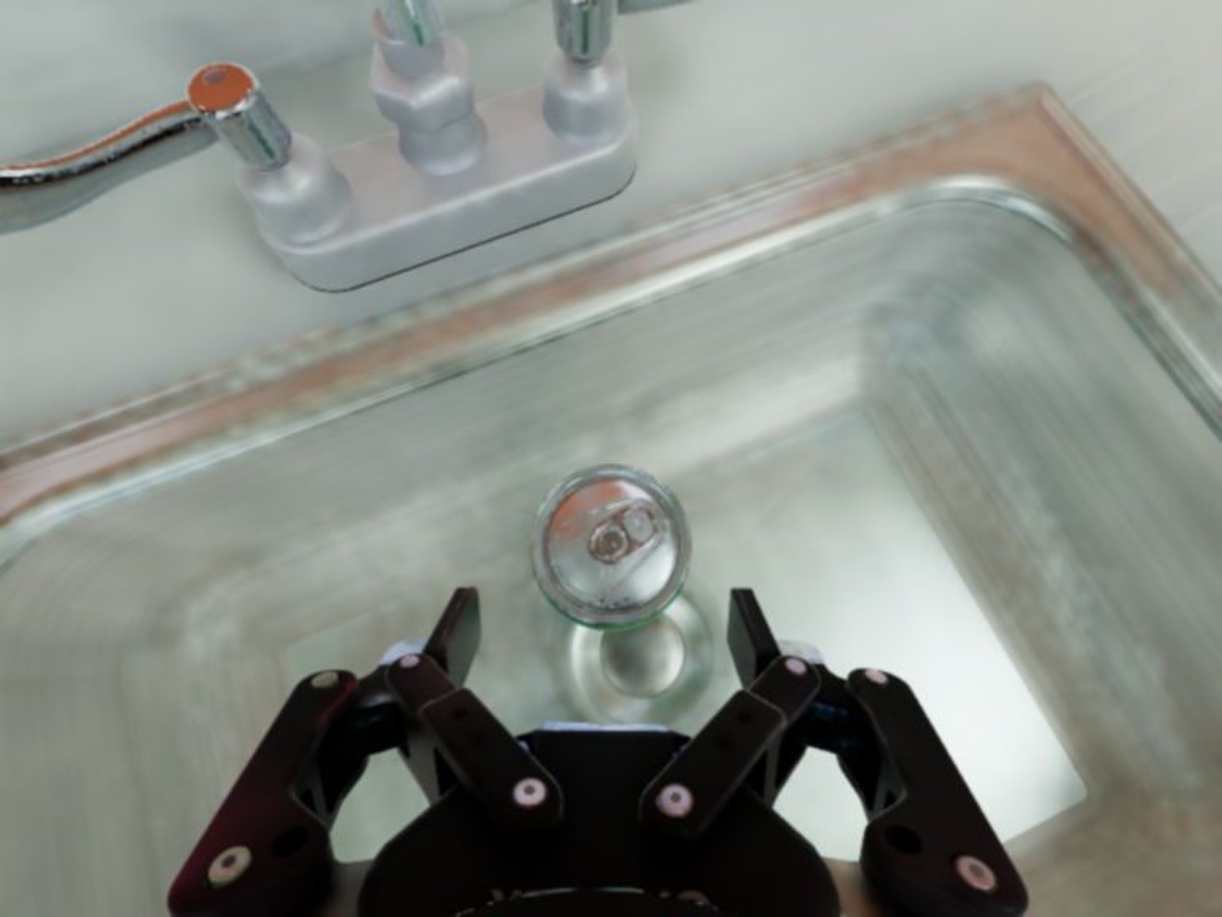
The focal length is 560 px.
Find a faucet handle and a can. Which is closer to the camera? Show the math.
Faucet handle: at (94, 171), depth ~ 14.2 cm
Can: at (629, 526), depth ~ 18.7 cm
Comparison: 14.2 < 18.7
Answer: faucet handle
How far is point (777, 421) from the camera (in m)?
0.30
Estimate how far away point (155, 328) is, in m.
0.20
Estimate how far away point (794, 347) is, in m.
0.29
